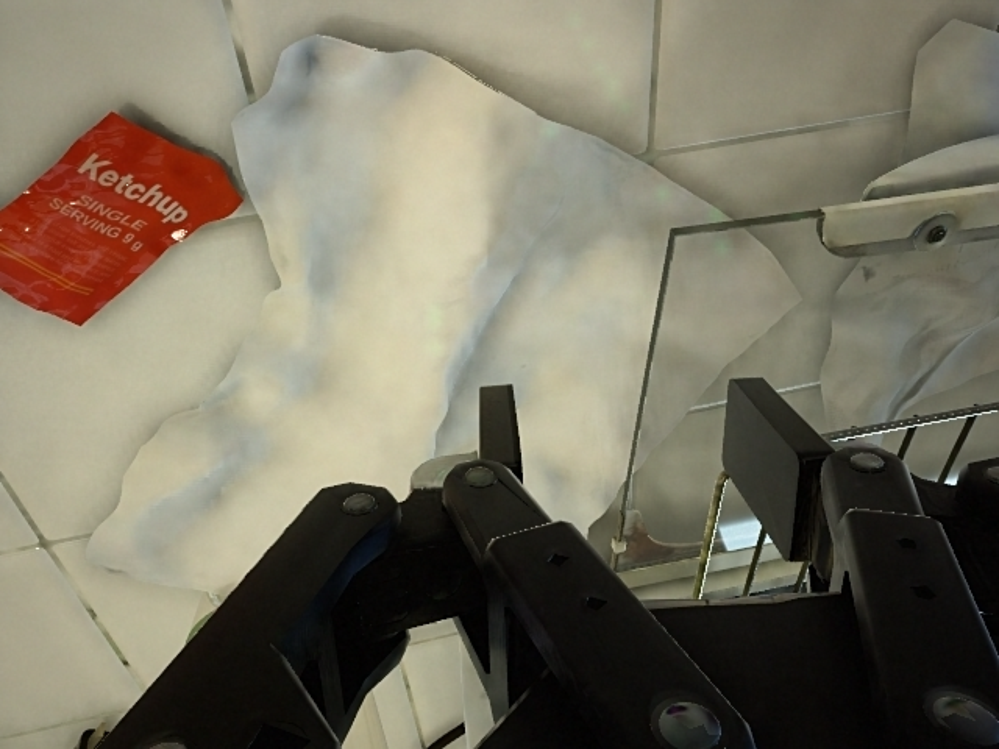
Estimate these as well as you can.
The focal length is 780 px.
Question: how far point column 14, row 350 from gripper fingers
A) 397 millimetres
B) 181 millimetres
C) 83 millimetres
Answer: B)

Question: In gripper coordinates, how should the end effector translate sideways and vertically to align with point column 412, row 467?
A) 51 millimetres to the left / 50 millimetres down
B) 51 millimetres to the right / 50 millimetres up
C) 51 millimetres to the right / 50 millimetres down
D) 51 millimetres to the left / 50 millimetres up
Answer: A)

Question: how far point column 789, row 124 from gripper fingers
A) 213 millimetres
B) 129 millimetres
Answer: B)

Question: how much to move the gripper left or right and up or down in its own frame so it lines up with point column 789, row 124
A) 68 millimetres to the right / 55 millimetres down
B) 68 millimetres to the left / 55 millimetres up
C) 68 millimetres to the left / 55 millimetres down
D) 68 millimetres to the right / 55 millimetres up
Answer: D)

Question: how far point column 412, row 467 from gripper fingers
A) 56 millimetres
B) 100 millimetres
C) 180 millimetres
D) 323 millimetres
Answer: B)

